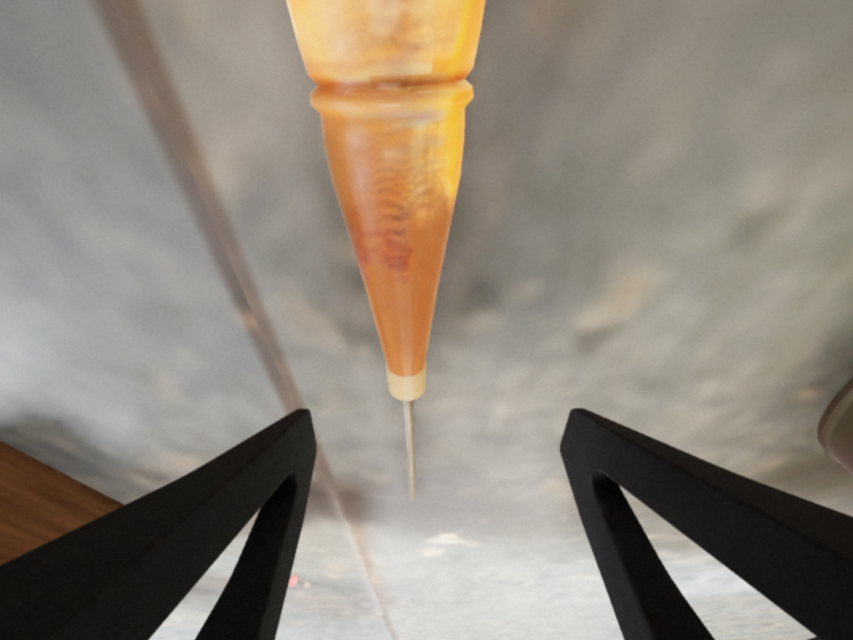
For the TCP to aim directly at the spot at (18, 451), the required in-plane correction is 23.9 centimeters left and 8.6 centimeters down.
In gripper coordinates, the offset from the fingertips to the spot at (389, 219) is 1.2 centimeters left, 4.8 centimeters up and 1.8 centimeters forward.
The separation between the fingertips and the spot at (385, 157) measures 6.3 centimeters.
